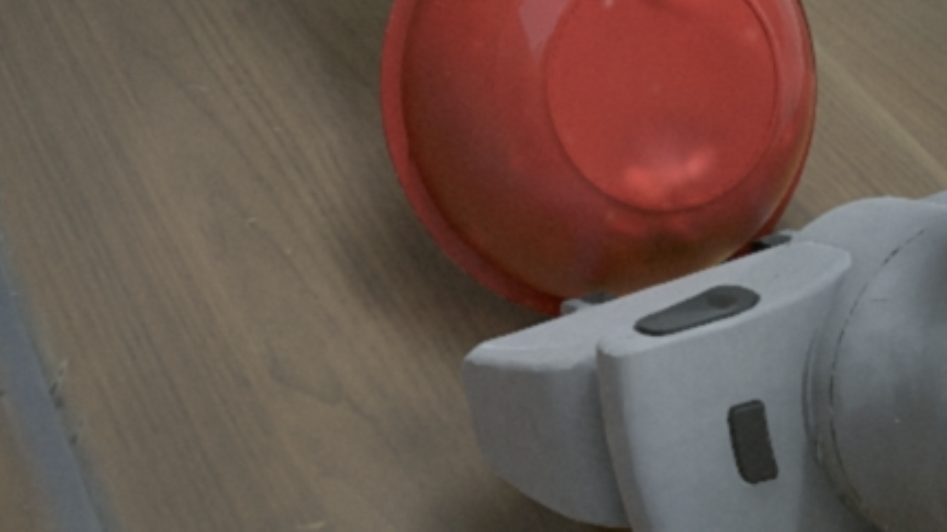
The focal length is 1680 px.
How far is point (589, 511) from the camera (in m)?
0.456
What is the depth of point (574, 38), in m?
0.540
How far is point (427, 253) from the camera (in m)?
0.627
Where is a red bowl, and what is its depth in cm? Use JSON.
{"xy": [653, 133], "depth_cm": 54.8}
